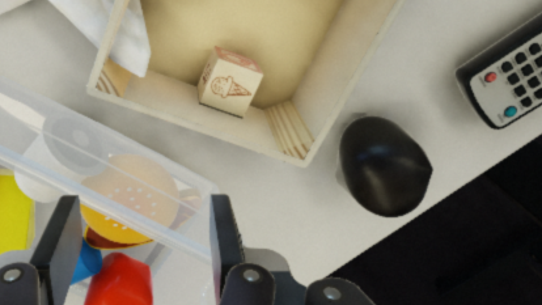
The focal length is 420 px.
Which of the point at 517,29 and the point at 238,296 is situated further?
the point at 517,29

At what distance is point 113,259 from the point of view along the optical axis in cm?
31.4

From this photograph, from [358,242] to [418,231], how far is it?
3.720ft

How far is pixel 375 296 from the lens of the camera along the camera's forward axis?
1555 mm

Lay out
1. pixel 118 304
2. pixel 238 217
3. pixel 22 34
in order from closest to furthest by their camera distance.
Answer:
pixel 22 34
pixel 118 304
pixel 238 217

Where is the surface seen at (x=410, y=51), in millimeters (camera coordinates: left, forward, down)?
(-88, 298, -68)

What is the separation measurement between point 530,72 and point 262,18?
0.17 m

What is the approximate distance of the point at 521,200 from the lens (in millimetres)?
614

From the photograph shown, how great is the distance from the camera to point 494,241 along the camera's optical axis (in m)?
1.51

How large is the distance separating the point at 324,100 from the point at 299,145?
30 millimetres

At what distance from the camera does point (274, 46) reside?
0.896 ft

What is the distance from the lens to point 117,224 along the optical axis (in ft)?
0.92

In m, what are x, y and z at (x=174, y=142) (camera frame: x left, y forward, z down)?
(0.070, 0.297, -0.008)

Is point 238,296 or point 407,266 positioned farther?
point 407,266

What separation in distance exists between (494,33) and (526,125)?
79 mm

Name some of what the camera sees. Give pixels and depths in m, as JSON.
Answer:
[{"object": "ice cream picture cube", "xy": [223, 77], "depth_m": 0.246}, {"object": "red rounded toy", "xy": [127, 289], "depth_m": 0.298}, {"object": "remote control", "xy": [498, 93], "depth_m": 0.301}]

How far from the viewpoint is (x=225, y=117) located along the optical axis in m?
0.25

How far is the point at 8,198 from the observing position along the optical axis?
0.912ft
